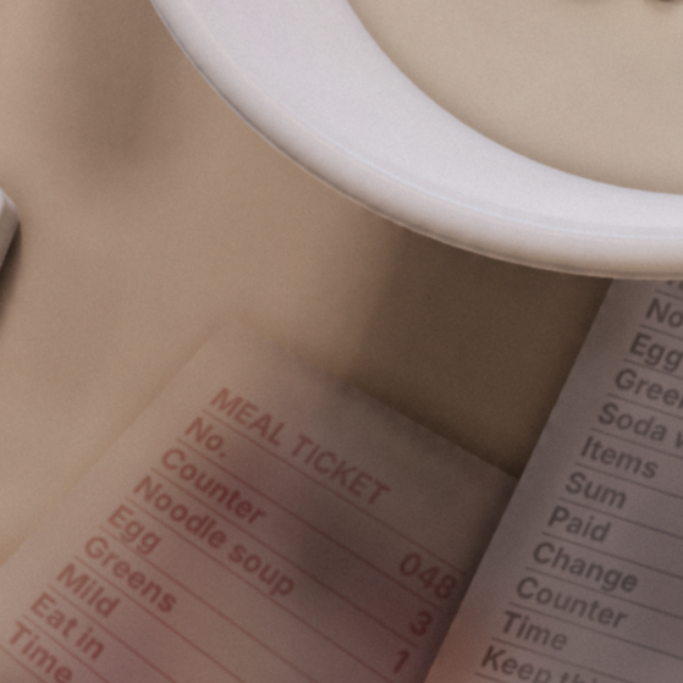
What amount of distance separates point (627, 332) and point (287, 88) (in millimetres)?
99

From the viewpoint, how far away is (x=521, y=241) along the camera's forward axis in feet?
2.18

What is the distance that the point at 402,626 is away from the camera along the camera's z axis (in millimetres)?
753

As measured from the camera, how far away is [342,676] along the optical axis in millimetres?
753

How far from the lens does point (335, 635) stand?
2.479 feet

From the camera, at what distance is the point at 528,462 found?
0.75 meters

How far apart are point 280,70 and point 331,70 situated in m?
0.02

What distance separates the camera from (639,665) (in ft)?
2.42

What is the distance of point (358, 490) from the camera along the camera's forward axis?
0.76 metres

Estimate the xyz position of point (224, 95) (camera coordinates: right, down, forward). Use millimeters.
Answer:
(-18, -39, 688)

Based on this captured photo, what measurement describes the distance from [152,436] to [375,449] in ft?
0.14

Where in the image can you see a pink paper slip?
[253, 506]

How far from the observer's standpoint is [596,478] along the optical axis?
2.464ft

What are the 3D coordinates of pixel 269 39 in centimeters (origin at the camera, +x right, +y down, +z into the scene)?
(-1.2, -4.8, 70.0)
